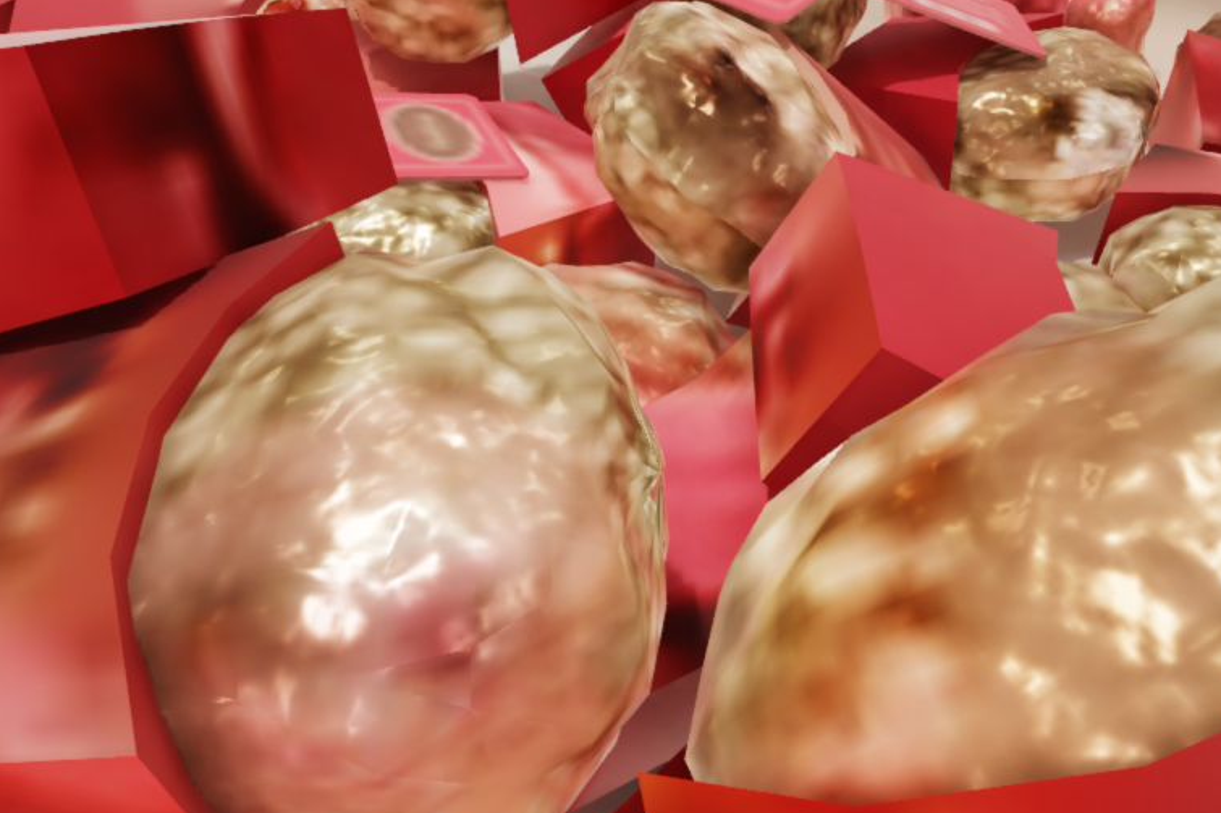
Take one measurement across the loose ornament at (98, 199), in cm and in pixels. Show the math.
Physical size ≈ 3.2 cm
Edges: (51, 30), (125, 297)
Size in the image = √((125 − 51)² + (297 − 30)²) = 277 px
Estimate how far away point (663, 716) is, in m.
0.13
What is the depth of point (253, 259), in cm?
12.0
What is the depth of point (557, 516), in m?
0.08
